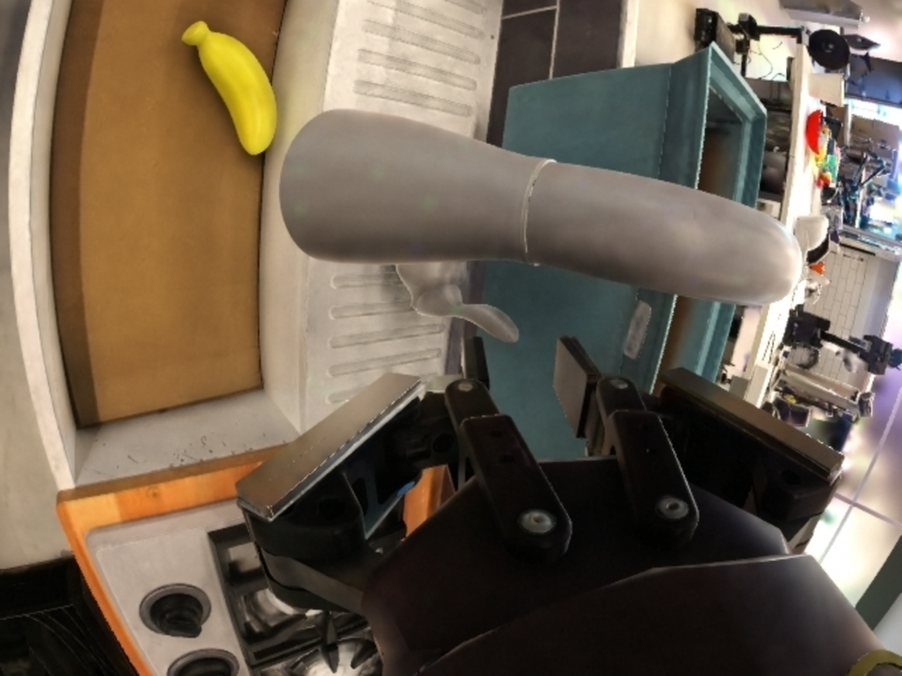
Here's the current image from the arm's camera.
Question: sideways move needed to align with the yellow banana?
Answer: Approximately 14.8 centimeters to the left.

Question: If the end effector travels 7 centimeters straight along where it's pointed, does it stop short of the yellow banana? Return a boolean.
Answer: True

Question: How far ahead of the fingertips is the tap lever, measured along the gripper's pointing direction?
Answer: It's 6.1 centimeters.

